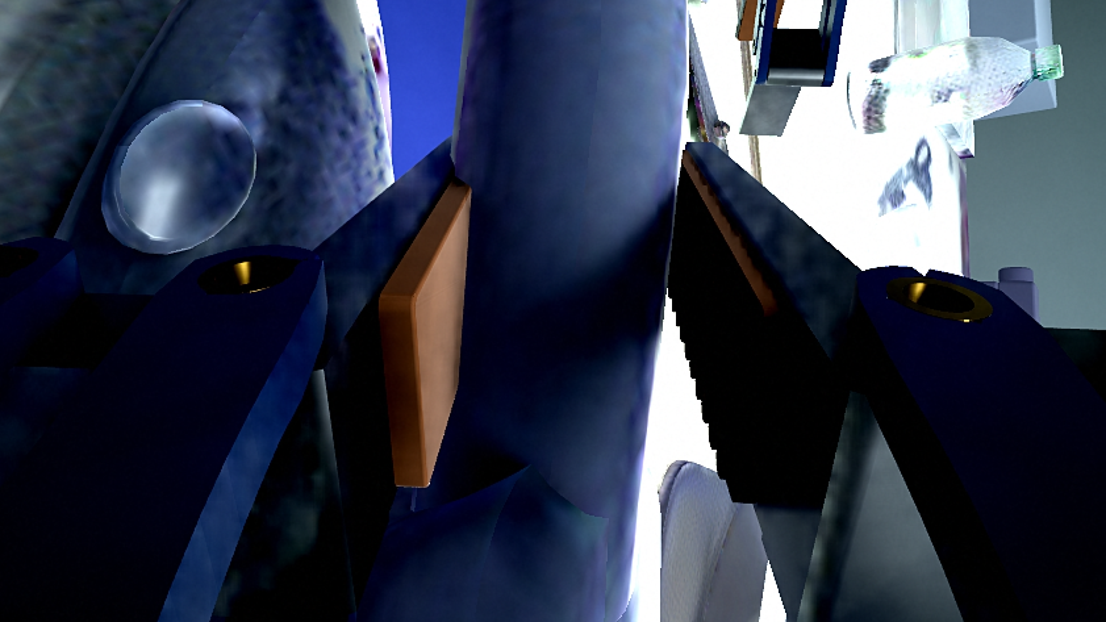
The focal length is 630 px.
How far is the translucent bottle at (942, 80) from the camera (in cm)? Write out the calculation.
Real size ~ 8.1 cm
Opposite edges: (936, 43), (949, 123)
Size in the image = sqrt((949 - 936)**2 + (123 - 43)**2) = 81 px
Depth = focal length * real size / size in the image = 630 * 8.1 / 81 = 63.0 cm
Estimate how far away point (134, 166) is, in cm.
9.2
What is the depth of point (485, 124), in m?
0.080
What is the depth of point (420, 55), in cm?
26.4
